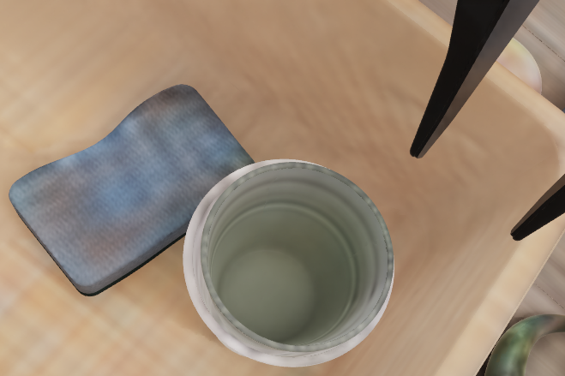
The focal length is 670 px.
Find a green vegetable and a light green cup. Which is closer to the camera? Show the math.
Green vegetable: at (511, 351), depth ≈ 37.5 cm
Light green cup: at (326, 266), depth ≈ 32.7 cm
Comparison: 32.7 < 37.5
Closer: light green cup
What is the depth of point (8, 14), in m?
0.386
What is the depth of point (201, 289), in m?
0.292
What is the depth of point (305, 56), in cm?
34.9
